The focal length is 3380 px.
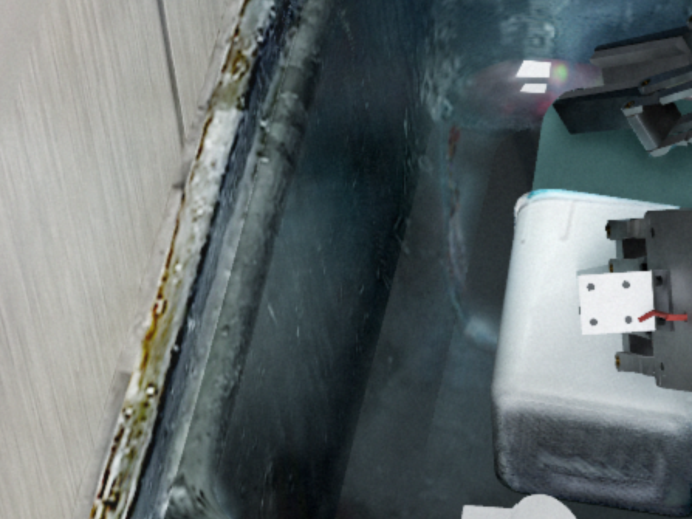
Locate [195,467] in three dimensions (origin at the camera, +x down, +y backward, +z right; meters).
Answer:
(0.091, -1.484, -0.066)

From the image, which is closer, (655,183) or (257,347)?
(257,347)

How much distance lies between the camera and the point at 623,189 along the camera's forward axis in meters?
1.824

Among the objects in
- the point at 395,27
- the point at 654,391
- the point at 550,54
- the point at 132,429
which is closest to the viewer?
the point at 132,429

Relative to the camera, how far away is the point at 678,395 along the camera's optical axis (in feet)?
5.442

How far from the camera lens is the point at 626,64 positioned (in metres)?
1.814

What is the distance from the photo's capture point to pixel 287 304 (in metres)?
1.600

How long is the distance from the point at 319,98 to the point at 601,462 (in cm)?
24.4

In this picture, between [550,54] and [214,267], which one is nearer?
[214,267]

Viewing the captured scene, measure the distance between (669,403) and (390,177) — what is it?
0.223 metres

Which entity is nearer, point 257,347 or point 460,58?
point 257,347

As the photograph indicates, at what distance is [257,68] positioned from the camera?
1583 mm

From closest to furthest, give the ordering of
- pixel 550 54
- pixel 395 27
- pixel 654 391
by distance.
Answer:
pixel 654 391 < pixel 395 27 < pixel 550 54

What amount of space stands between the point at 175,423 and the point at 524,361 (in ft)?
0.811

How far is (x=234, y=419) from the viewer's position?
1.518 meters

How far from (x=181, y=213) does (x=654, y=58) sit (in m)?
0.367

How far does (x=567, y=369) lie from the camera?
1670 millimetres

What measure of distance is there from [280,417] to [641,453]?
200 mm

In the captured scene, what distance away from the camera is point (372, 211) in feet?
5.772

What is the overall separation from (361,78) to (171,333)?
26.1 centimetres

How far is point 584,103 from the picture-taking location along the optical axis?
1.780 m

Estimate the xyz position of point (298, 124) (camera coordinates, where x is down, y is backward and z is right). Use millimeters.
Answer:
(-64, -1598, -23)

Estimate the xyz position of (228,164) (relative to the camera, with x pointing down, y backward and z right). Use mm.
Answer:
(-43, -1550, -54)
